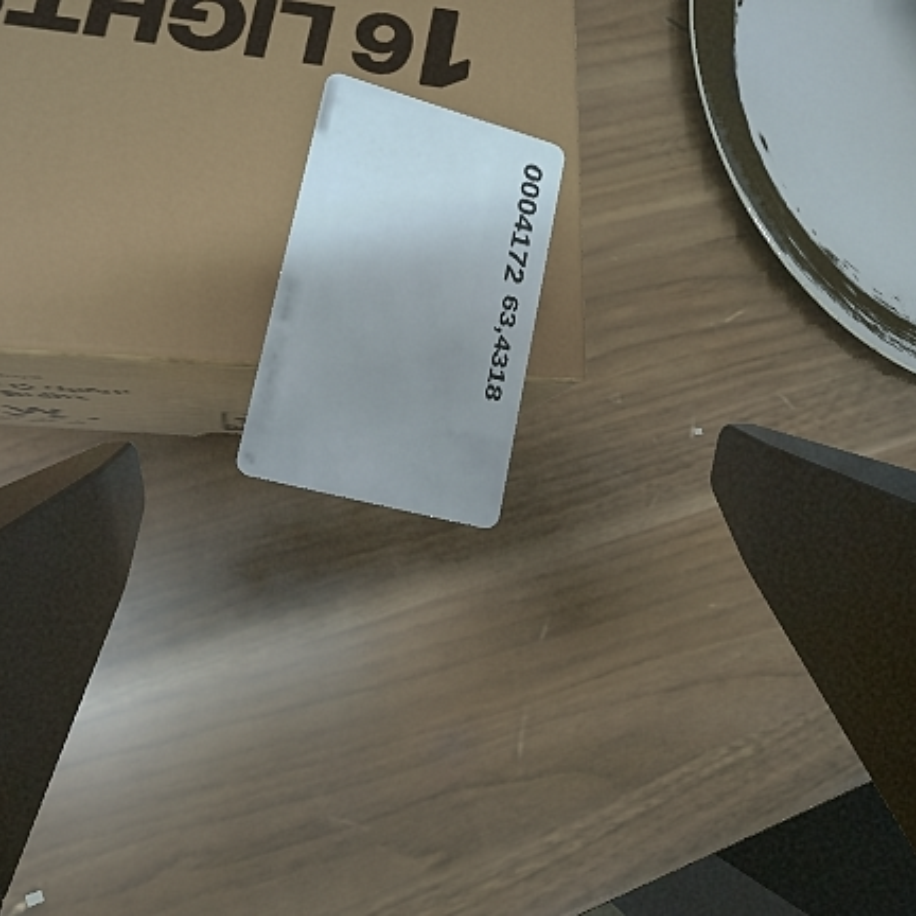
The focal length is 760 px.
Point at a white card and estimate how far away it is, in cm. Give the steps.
Location: (461, 268)
Edges: (364, 502), (451, 110)
Apparent size = √((451 − 364)² + (502 − 110)²) = 402 px
Physical size ≈ 8.5 cm
Distance from the camera = focal length × physical size ÷ apparent size = 760 × 8.5 ÷ 402 = 16.1 cm
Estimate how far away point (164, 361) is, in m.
0.15
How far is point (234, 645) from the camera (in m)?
0.23
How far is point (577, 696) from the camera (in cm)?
24.8
